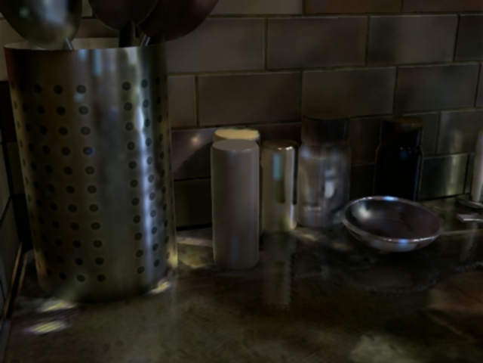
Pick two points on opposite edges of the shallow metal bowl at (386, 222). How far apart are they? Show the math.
Actual size ~ 8.5 cm
Edges: (340, 215), (442, 232)
Size in the image = sqrt((442 - 340)**2 + (232 - 215)**2) = 103 px
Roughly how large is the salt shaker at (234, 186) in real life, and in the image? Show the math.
Actual size ~ 10.6 cm
Edges: (234, 139), (234, 270)
Size in the image = 270 - 139 = 131 px
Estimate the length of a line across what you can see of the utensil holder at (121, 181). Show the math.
Actual size ~ 21.2 cm
Edges: (84, 38), (100, 303)
Size in the image = sqrt((100 - 84)**2 + (303 - 38)**2) = 265 px
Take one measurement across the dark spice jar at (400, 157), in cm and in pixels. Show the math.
Actual size ~ 4.5 cm
Edges: (375, 155), (423, 160)
Size in the image = sqrt((423 - 375)**2 + (160 - 155)**2) = 48 px
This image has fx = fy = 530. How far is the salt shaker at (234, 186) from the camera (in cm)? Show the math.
Distance = focal length * actual size / size in the image = 530 * 10.6 / 131 = 42.9 cm
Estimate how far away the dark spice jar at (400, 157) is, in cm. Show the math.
Distance = focal length * actual size / size in the image = 530 * 4.5 / 48 = 49.7 cm
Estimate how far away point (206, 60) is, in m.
0.47
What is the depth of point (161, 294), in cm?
39.8
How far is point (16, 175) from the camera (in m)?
0.46
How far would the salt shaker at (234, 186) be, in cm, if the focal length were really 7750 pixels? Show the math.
Distance = focal length * actual size / size in the image = 7750 * 10.6 / 131 = 627.1 cm
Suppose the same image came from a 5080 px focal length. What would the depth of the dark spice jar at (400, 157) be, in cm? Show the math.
Distance = focal length * actual size / size in the image = 5080 * 4.5 / 48 = 476.2 cm
